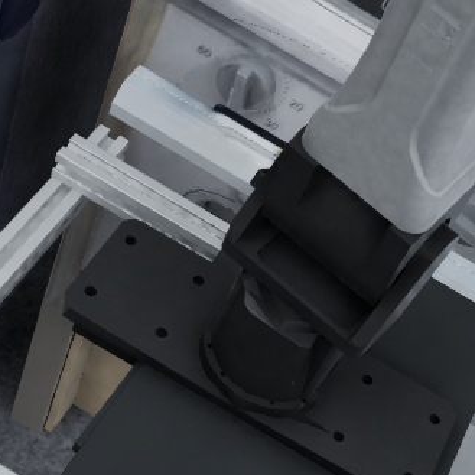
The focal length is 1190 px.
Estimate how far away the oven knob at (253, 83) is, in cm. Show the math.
Real size: about 4.2 cm
Edge pixels: (216, 83), (275, 83)
Apparent size = 275 - 216 = 59 px
Depth = focal length * real size / apparent size = 1190 * 4.2 / 59 = 84.7 cm
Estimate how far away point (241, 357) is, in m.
0.554
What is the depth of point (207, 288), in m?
0.606
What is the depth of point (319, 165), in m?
0.488
